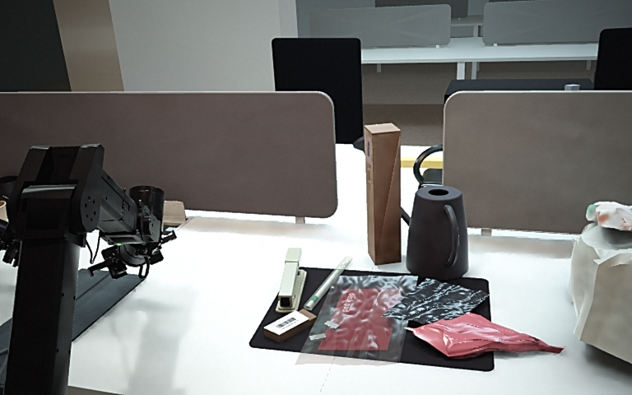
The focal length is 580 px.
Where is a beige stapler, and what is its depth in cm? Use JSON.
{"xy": [291, 302], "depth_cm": 106.1}
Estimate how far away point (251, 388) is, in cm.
87.4
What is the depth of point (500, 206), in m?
1.289
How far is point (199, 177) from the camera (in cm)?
148.5
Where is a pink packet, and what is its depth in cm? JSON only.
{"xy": [448, 333], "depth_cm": 93.3}
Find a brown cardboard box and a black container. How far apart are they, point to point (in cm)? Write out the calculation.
Brown cardboard box: pixel (388, 137), depth ≈ 112.6 cm
Black container: pixel (444, 241), depth ≈ 111.2 cm
Gap in the image plane ≈ 22.8 cm
Depth gap = 112.6 - 111.2 = 1.4 cm
Straight-line distance = sqrt(gap in the image plane^2 + depth gap^2) = sqrt(22.8^2 + 1.4^2) = 22.8 cm
